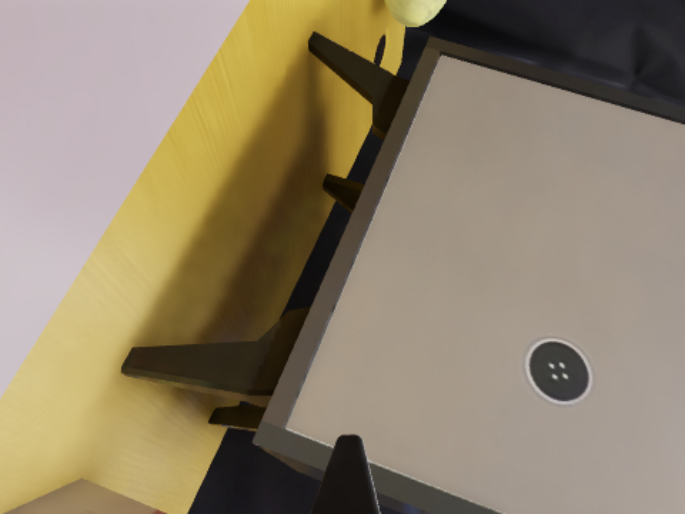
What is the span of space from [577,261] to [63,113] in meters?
0.36

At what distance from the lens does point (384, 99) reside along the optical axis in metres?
0.52

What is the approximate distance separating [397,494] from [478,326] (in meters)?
0.13

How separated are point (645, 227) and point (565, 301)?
0.10m

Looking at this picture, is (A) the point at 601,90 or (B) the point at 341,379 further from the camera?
(A) the point at 601,90

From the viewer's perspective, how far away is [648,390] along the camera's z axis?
0.37 metres

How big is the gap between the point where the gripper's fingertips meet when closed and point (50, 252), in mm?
140

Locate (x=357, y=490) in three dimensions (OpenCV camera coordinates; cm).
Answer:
(0.3, 4.2, 9.6)

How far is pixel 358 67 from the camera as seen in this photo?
1.742 ft

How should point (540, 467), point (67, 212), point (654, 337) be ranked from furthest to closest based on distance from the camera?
1. point (654, 337)
2. point (540, 467)
3. point (67, 212)

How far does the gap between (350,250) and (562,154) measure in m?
0.21

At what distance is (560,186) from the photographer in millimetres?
442

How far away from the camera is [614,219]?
428 millimetres

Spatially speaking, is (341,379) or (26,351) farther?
(341,379)

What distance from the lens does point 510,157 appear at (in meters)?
0.46

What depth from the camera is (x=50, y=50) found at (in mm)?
168

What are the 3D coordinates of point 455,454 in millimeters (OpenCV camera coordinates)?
(76, 133, 355)

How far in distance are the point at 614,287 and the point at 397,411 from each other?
19.4cm

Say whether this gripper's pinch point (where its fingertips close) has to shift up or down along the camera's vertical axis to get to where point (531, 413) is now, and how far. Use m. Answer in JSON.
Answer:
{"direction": "down", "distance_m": 0.066}

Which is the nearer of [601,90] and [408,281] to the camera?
[408,281]

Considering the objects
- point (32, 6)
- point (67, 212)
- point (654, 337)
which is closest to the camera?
point (32, 6)

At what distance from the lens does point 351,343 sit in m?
0.39

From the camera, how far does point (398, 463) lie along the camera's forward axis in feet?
1.16

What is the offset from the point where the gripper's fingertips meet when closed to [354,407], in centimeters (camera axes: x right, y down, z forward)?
(0.7, 6.2, 25.2)

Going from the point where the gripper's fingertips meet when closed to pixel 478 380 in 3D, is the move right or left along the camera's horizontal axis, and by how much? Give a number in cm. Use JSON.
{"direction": "right", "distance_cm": 9.5}

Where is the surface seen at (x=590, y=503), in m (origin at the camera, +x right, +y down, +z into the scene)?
(0.161, 0.160, 0.339)

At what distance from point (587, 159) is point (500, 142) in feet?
0.25
